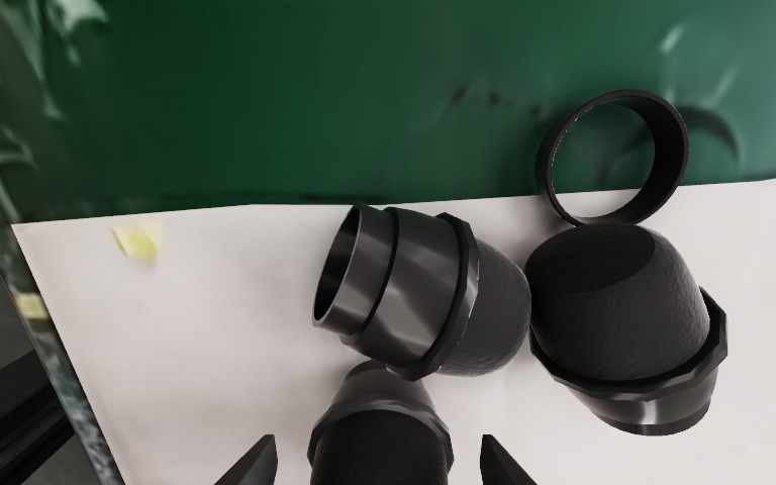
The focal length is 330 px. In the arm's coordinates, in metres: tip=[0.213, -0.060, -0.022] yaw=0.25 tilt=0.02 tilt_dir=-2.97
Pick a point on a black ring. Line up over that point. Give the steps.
Black ring: at (657, 186)
Where the gripper would land: (379, 425)
Gap right in the image ~ 0.093 m
Gap up in the image ~ 0.085 m
Image right, in the arm's axes = (cos(yaw), sin(yaw)) = (cos(0.25), sin(0.25)) = (0.969, 0.247)
Image up, in the arm's axes = (-sin(yaw), cos(yaw)) = (-0.247, 0.969)
Move = gap right * image right + gap up * image up = 0.093 * (0.969, 0.247) + 0.085 * (-0.247, 0.969) = (0.069, 0.105) m
New position = tip + move = (0.213, -0.060) + (0.069, 0.105) = (0.282, 0.045) m
Distance to move = sqrt(0.069**2 + 0.105**2) = 0.126 m
Lined up already (within 0.02 m)? 0.126 >= 0.02, so no
